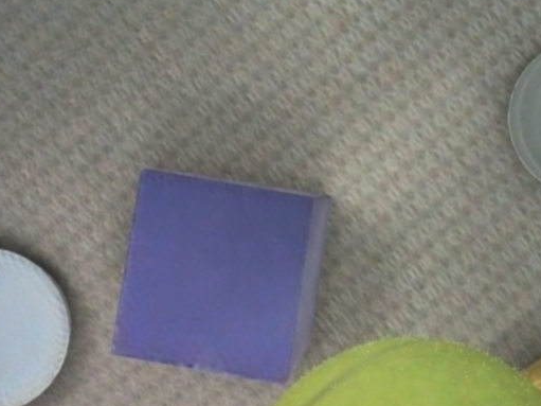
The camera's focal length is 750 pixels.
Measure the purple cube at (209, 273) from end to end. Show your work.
True size: about 8.4 cm
Edge pixels: (126, 259), (317, 291)
Apparent size = sqrt((317 - 126)^2 + (291 - 259)^2) = 194 px
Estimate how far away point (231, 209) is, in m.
0.285
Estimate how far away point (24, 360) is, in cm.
34.7
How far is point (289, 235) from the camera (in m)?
0.286
